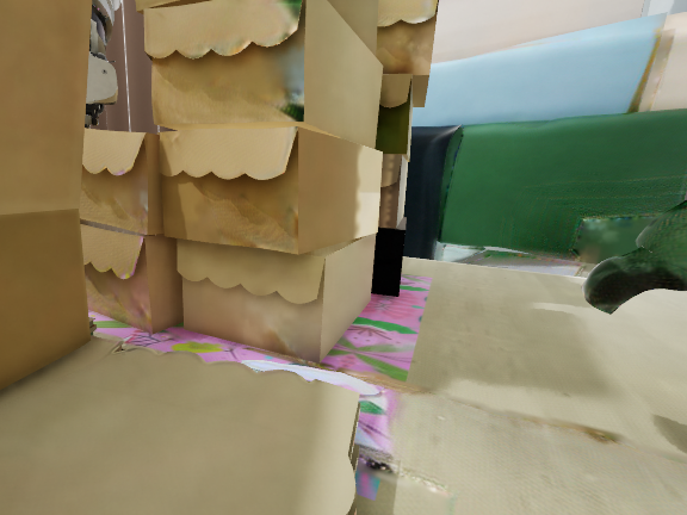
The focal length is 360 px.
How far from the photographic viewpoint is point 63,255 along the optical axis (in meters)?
0.162

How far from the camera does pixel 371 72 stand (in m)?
0.284

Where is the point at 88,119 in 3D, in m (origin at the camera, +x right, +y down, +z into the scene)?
(-0.257, -0.139, 0.334)

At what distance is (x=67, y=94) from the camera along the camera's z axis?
147 mm

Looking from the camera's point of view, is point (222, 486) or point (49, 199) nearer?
point (222, 486)

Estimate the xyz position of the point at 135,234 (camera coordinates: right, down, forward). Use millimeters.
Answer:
(-149, -17, 240)

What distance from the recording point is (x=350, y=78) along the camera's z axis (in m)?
0.246

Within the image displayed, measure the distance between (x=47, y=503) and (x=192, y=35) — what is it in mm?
226

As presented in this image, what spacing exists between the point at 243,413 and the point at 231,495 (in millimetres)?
36

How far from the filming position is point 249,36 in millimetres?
190

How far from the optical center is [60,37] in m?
0.138

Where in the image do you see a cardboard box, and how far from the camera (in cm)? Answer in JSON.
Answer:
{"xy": [283, 212], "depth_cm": 19.7}

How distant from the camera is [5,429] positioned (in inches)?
4.57

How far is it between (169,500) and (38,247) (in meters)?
0.126

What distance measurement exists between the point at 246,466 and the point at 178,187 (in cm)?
17.9

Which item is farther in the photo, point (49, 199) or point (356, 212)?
point (356, 212)

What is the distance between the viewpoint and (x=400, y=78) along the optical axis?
334 mm

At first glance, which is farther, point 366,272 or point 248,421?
point 366,272
